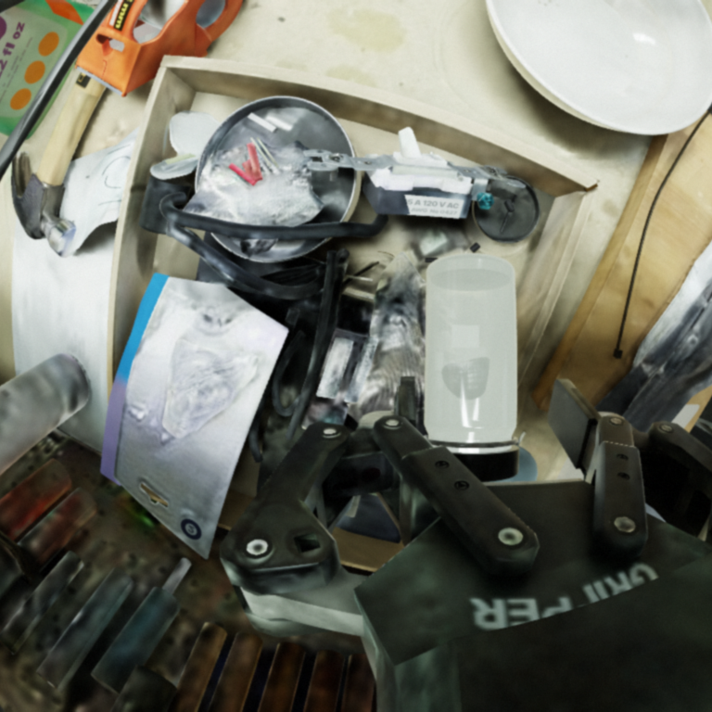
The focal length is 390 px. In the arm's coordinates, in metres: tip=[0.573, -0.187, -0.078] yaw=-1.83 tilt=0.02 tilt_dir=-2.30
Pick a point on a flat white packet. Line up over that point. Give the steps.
Flat white packet: at (171, 439)
Spot straight below the gripper: (481, 390)
Offset right in the image ≈ -0.170 m
Offset up in the image ≈ -0.047 m
Image right, in the arm's axes = (cos(yaw), sin(yaw)) = (cos(-1.83), sin(-1.83)) = (-0.256, -0.967)
Image up, in the arm's axes = (-sin(yaw), cos(yaw)) = (0.967, -0.256)
Move = offset right × image right + offset up × image up = -0.170 × (-0.256, -0.967) + (-0.047) × (0.967, -0.256) = (-0.002, 0.176) m
New position = tip + move = (0.573, -0.187) + (-0.002, 0.176) = (0.571, -0.011) m
Length of the move = √((-0.002)² + 0.176²) = 0.176 m
Lined up to begin with (within 0.02 m)? 0.176 ≥ 0.02, so no
